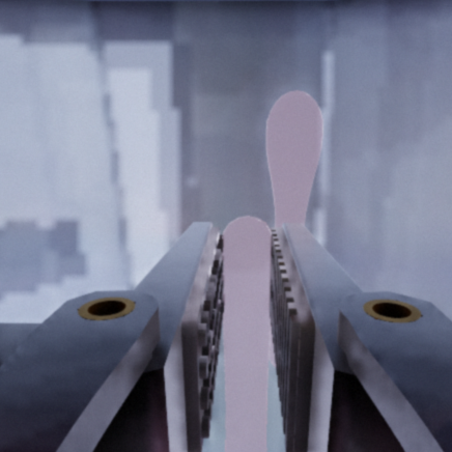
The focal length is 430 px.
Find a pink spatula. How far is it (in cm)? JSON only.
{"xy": [292, 129], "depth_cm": 16.5}
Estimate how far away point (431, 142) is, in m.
0.156
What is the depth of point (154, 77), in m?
0.157
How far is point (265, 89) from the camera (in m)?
0.161
